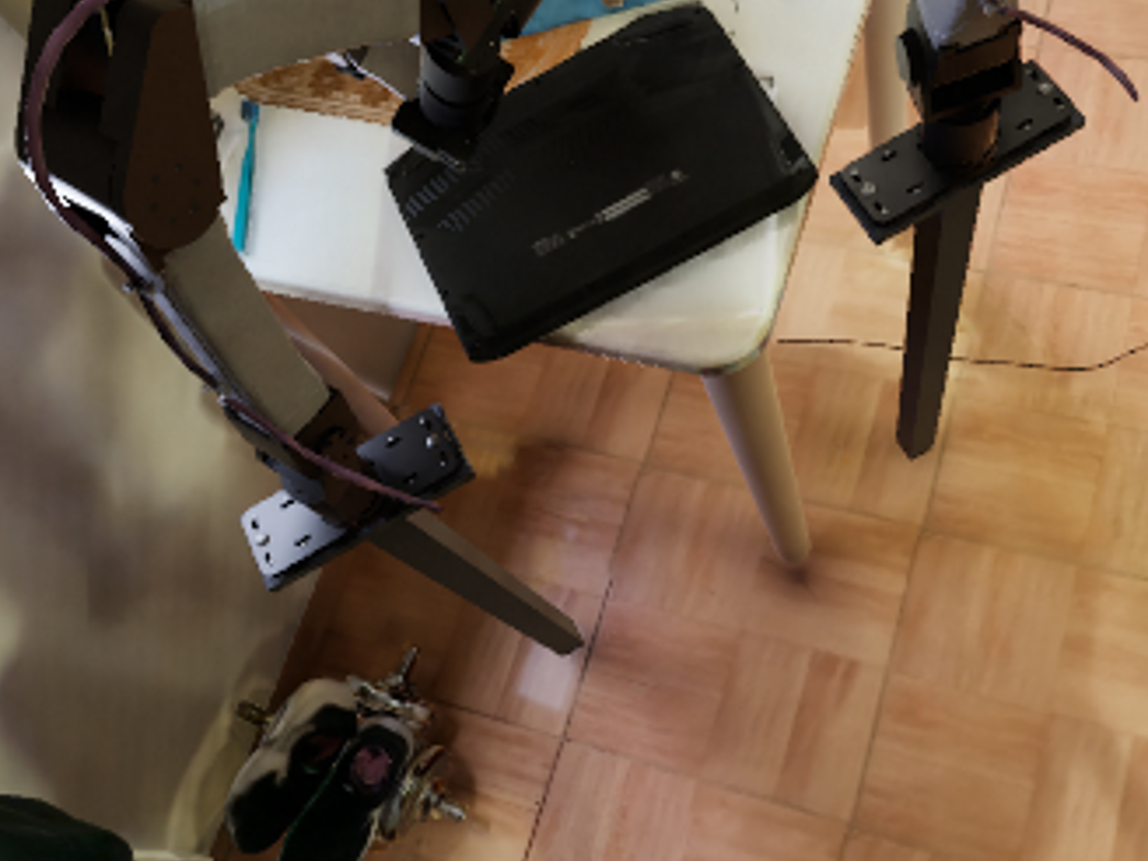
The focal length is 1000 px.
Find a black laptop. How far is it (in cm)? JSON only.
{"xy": [659, 187], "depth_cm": 92.0}
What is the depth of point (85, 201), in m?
0.547
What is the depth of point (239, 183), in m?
1.039
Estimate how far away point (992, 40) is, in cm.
74.7
